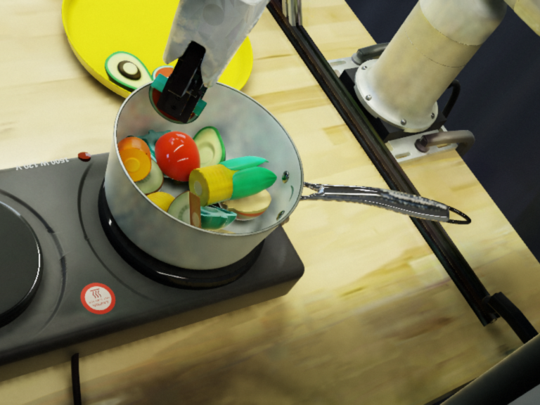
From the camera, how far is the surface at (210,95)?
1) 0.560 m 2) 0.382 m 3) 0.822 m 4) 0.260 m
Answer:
3)
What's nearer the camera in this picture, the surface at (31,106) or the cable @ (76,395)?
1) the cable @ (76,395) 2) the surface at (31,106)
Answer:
1)
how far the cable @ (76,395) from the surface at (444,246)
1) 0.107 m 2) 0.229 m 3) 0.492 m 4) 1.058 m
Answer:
3)
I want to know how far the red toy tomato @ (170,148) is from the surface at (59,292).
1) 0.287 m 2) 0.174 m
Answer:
2)
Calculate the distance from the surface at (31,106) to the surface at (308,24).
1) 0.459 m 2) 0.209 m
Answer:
1)
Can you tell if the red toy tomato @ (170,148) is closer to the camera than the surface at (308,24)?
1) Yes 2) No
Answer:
1)
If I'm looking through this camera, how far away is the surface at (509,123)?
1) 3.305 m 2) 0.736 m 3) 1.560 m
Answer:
3)
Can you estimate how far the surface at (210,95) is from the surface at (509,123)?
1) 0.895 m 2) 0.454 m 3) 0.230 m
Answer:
1)
